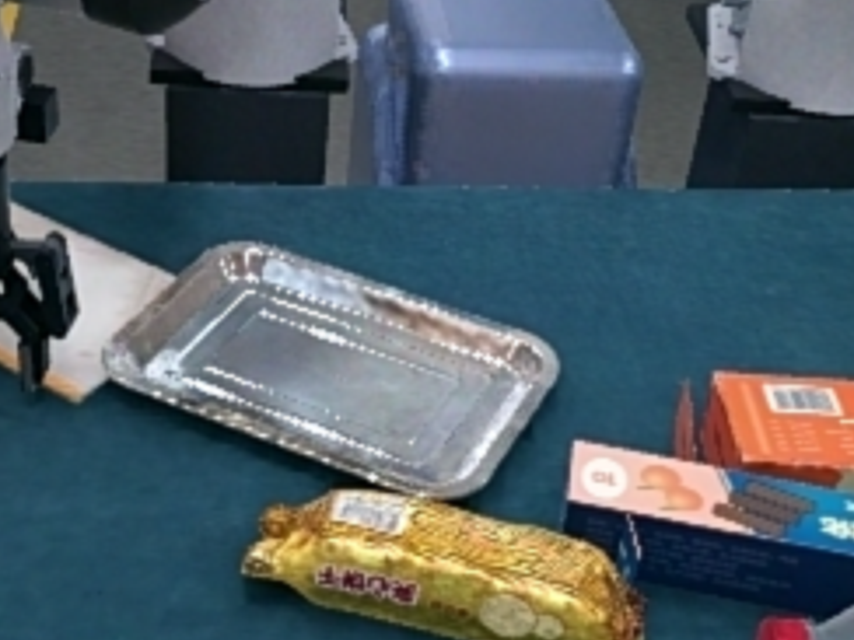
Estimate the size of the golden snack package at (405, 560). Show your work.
Actual span ≈ 20.6 cm
Edges: (259, 524), (643, 620)
Span in the image = √((643 - 259)² + (620 - 524)²) = 396 px
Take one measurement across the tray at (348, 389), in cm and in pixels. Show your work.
Actual span ≈ 25.7 cm
Edges: (143, 306), (520, 431)
Span in the image = √((520 - 143)² + (431 - 306)²) = 397 px
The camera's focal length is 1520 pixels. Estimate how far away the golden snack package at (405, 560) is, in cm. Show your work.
Distance = focal length · actual span / span in the image = 1520 · 20.6 / 396 = 79.1 cm
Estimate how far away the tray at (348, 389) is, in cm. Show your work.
Distance = focal length · actual span / span in the image = 1520 · 25.7 / 397 = 98.4 cm
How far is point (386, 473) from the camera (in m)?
0.866
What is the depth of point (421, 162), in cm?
135.9
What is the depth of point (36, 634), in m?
0.776
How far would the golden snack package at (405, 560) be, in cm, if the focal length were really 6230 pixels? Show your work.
Distance = focal length · actual span / span in the image = 6230 · 20.6 / 396 = 324.1 cm
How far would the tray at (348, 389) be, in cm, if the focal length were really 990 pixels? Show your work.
Distance = focal length · actual span / span in the image = 990 · 25.7 / 397 = 64.1 cm
